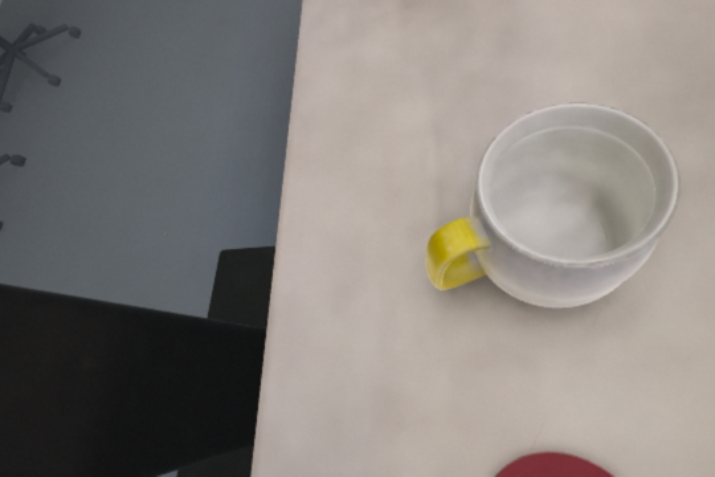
Operator: How wide does the white mug measure, in cm?
Robot: 8.5
Operator: I'd like the distance from the camera to the white mug. Measure in cm.
Robot: 21.5
